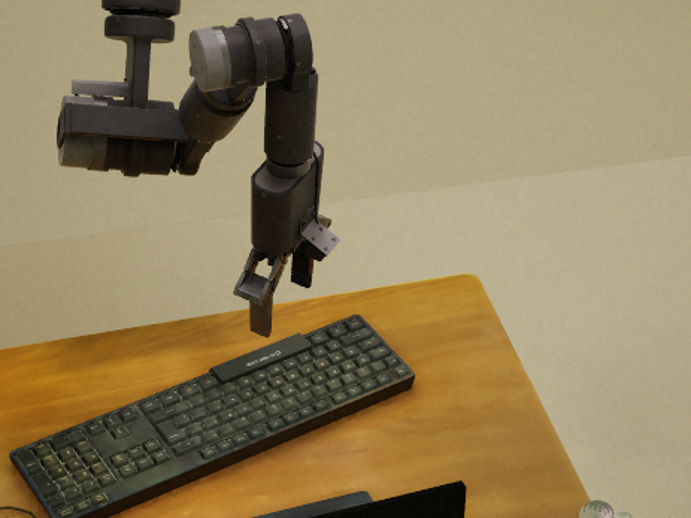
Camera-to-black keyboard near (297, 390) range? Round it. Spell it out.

two hundred ten centimetres

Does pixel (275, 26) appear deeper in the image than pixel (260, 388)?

no

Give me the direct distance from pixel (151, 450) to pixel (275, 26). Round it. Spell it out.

fifty-two centimetres

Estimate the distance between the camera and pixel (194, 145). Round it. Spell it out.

one hundred ninety-six centimetres

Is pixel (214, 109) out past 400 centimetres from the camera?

no

